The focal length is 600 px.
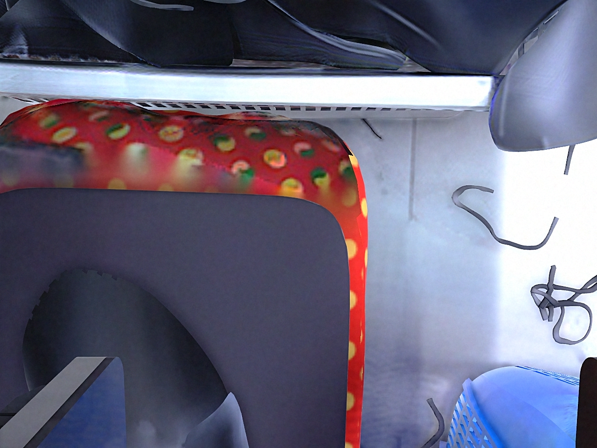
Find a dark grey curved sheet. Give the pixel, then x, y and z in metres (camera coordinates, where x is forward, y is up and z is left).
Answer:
[185,8], at (0.313, 0.112, 0.059)

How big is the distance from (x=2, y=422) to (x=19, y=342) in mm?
345

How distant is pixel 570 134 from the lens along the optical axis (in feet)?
1.107

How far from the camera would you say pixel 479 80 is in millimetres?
355

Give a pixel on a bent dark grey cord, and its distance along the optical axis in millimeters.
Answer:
(439,417), 600 millimeters

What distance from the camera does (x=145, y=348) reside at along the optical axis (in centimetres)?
35.9

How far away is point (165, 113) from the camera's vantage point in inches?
18.74

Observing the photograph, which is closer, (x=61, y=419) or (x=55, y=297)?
(x=61, y=419)

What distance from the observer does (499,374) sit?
1.801ft

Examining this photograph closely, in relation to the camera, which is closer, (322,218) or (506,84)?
(506,84)

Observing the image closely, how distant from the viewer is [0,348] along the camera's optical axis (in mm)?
397

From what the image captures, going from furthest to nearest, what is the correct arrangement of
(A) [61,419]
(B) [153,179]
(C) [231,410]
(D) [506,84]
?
1. (B) [153,179]
2. (C) [231,410]
3. (D) [506,84]
4. (A) [61,419]

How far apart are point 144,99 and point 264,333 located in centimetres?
16.6

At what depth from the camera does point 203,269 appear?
0.392 metres

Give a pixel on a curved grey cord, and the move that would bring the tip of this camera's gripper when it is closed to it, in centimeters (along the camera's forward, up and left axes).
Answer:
(552, 226), offset (48.2, 3.0, -24.1)

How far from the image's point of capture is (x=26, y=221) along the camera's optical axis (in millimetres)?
395

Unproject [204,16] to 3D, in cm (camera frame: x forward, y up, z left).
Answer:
(37.4, 12.9, 5.8)

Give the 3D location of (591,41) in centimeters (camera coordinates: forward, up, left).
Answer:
(34.5, 10.4, -16.8)

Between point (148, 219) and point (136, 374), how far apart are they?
10.0cm

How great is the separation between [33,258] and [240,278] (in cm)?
13.7
